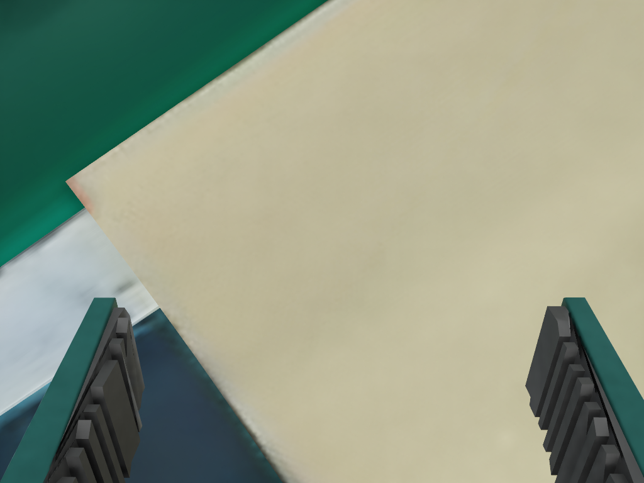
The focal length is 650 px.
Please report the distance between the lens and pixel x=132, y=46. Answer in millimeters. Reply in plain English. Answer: The estimated depth of pixel x=132, y=46 from the camera is 262 mm.
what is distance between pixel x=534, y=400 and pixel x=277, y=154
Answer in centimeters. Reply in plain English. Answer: Straight-line distance, pixel x=534, y=400 to pixel x=277, y=154: 15.3 cm.
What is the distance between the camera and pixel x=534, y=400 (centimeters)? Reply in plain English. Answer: The depth of pixel x=534, y=400 is 13.0 cm.
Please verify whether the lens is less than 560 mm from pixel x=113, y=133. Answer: yes
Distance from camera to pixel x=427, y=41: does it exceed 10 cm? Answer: yes
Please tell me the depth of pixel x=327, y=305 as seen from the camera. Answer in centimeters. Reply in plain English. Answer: Seen from the camera, pixel x=327, y=305 lies at a depth of 25.9 cm.
